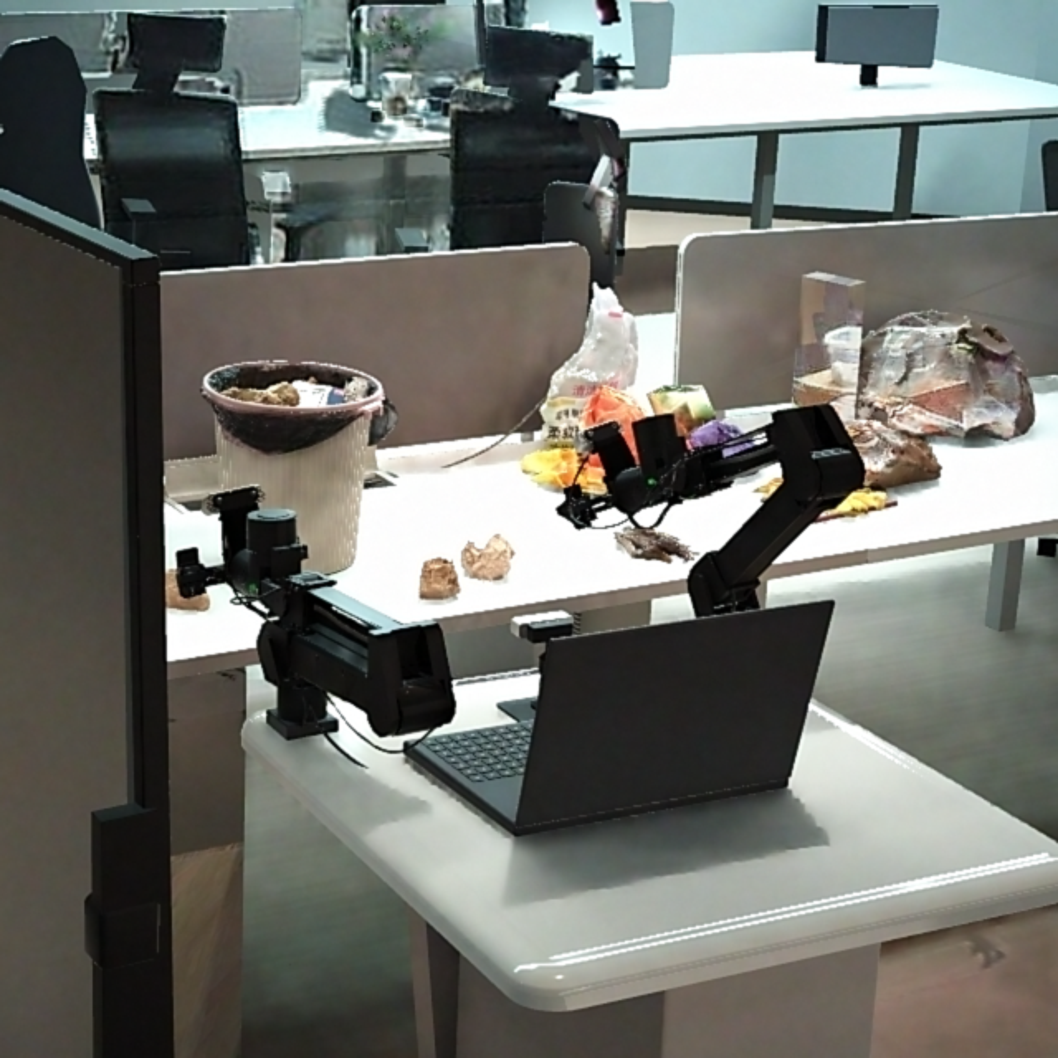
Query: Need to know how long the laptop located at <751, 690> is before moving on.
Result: Looks like 0.47 meters.
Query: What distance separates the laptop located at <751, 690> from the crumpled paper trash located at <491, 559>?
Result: About 0.84 meters, straight-line.
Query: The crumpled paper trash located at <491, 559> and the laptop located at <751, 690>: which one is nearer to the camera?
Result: The laptop is nearer the lens.
